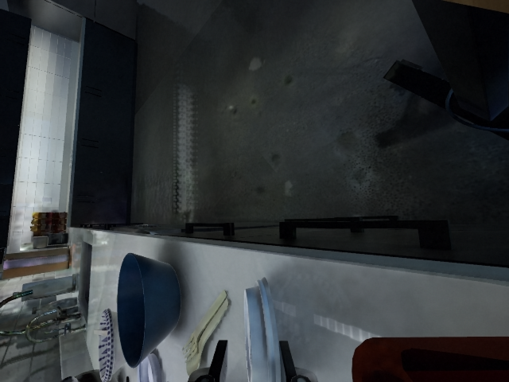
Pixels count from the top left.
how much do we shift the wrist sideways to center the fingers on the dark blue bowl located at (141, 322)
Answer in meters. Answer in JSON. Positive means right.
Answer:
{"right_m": -0.215}
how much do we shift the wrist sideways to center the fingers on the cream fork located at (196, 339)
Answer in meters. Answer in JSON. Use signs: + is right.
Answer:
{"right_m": -0.083}
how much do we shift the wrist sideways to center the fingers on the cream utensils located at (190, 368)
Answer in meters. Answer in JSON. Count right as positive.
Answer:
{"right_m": -0.093}
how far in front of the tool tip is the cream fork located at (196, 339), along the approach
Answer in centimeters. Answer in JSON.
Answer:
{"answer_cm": 15.5}
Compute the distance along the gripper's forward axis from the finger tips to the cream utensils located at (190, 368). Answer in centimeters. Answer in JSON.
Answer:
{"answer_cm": 16.5}
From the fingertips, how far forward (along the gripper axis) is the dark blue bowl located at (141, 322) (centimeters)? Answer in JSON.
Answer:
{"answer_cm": 26.7}
